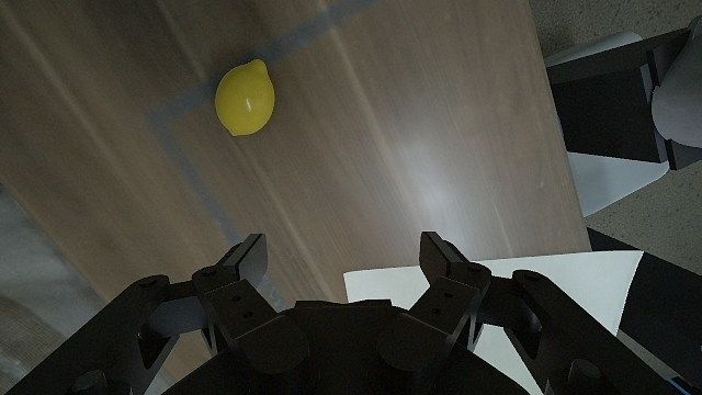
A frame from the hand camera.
Input: Vertically, in the tool's frame, how far is it from the tool tip's line to the yellow lemon in centimeters? Number only. Count down as positive.
Output: -10.2
Input: How far in front of the tool tip does the yellow lemon sit along the approach axis, ignoring sideways offset in centimeters? Number only.
Output: 16.3
Input: To aim at pixel [219, 61], where should the TCP go, across and up or down in centimeters? Number only. Positive means left and down.
Output: (15.4, -14.6)
